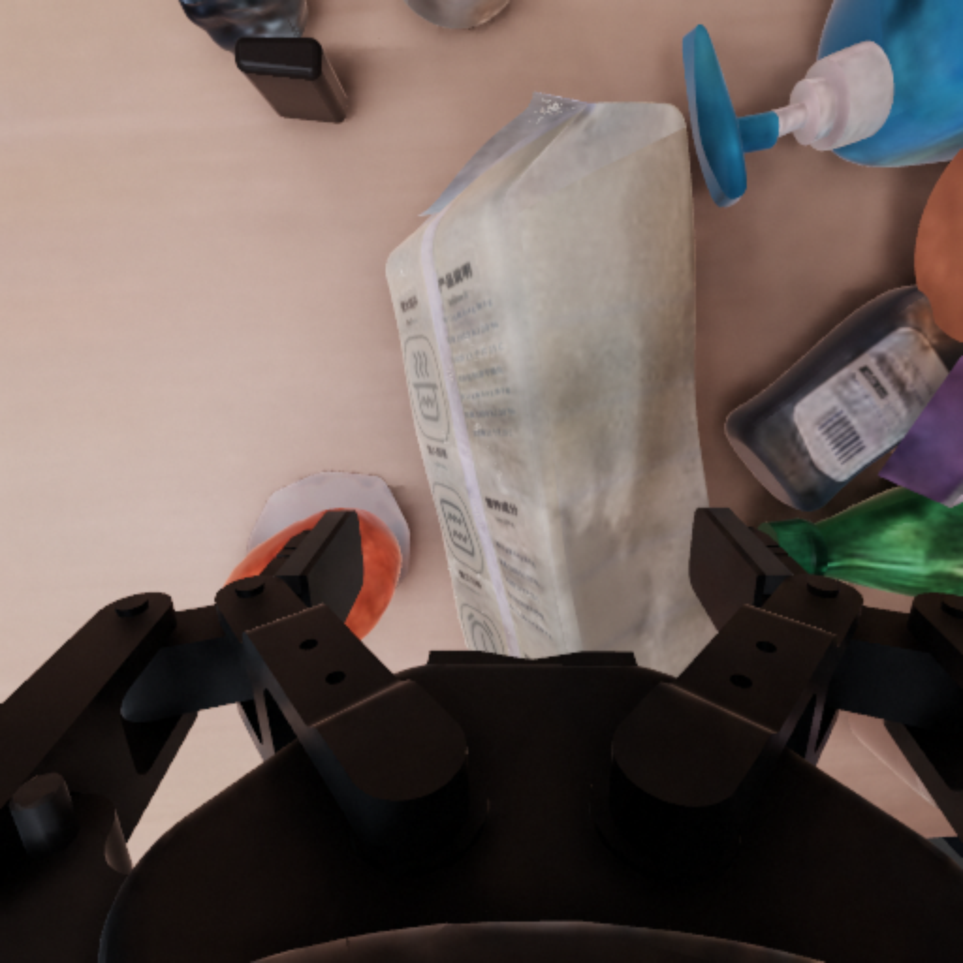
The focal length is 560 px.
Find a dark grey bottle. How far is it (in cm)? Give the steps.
Pixel: (883, 339)
Edge pixels: (810, 349), (892, 449)
Apparent span = sqrt((892 - 810)**2 + (449 - 349)**2) = 129 px
Real span ~ 5.9 cm
Distance = focal length * real span / apparent span = 560 * 5.9 / 129 = 25.6 cm
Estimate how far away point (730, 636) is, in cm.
7.7
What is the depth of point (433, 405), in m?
0.227
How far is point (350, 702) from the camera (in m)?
0.066
